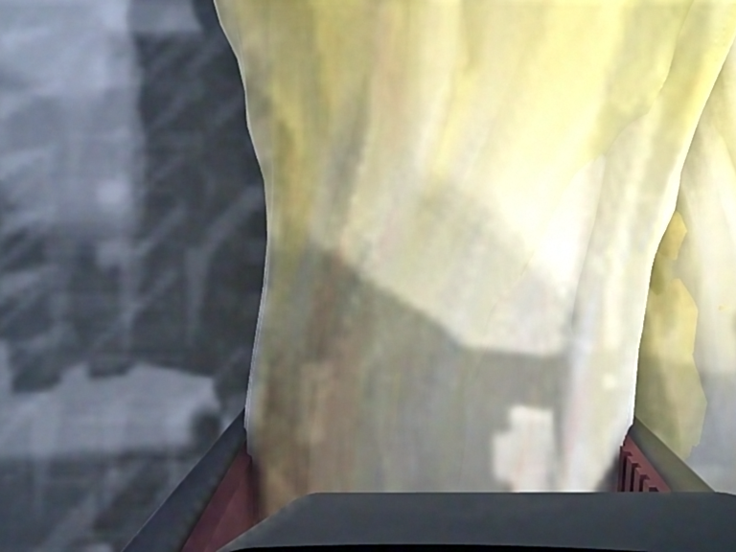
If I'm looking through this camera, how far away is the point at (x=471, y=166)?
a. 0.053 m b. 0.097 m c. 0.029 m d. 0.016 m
b.
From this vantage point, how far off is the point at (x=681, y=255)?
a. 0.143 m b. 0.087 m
a.
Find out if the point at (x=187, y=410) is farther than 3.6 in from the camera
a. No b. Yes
b.
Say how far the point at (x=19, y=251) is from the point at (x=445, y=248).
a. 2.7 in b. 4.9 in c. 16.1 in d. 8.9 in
b.
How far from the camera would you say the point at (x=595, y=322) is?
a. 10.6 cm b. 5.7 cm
a.
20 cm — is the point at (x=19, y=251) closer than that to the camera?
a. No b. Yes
b.
